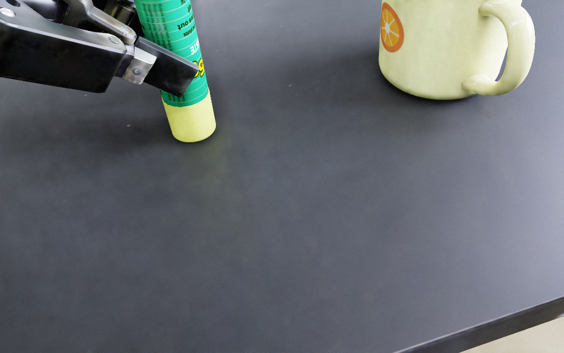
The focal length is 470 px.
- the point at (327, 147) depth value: 30.0cm
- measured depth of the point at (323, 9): 44.0cm
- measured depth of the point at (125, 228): 26.3cm
